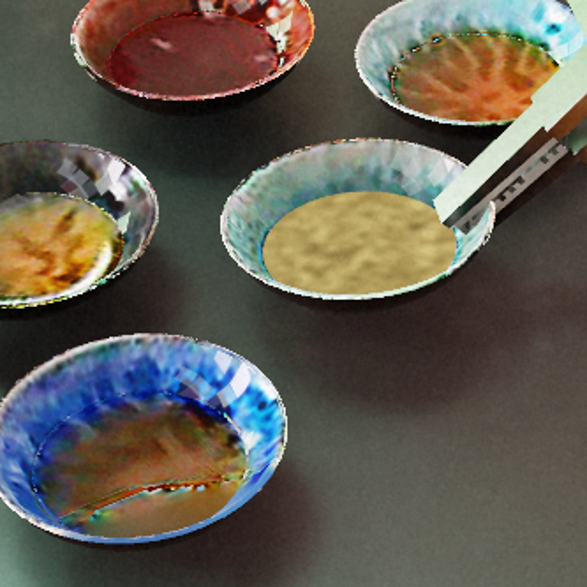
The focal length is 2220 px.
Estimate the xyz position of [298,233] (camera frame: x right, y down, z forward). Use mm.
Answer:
(2, -19, 704)

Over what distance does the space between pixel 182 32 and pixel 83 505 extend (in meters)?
0.237

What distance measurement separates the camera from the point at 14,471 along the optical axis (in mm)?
626

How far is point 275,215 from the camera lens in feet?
2.330

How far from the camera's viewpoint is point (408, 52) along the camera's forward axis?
785 mm

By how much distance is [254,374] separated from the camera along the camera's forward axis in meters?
0.641

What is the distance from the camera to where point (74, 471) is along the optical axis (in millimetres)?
631

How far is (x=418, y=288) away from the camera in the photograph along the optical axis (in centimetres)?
65.7

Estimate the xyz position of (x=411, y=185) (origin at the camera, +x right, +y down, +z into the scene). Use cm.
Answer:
(3.8, -3.5, 71.6)

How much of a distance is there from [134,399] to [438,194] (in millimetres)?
125

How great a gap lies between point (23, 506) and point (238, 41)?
242 millimetres

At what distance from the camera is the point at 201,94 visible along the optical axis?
772 millimetres

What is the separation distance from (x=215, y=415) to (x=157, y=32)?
20.4cm

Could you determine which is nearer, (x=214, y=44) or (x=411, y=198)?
(x=411, y=198)

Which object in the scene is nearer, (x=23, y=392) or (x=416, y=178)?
(x=23, y=392)

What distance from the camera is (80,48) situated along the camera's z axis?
0.777 meters

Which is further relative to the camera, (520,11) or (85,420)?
(520,11)
